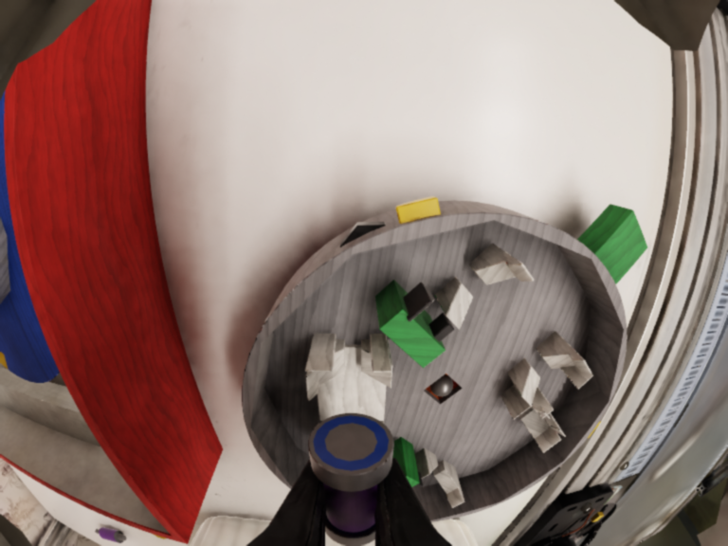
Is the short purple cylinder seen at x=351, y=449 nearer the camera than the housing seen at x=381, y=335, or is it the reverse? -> the short purple cylinder
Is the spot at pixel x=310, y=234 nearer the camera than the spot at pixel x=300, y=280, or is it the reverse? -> the spot at pixel x=300, y=280
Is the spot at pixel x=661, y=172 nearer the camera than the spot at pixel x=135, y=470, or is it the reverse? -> the spot at pixel x=135, y=470
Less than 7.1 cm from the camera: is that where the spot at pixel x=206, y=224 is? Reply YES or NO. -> NO
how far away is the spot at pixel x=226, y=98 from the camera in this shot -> roughly 10.4 cm
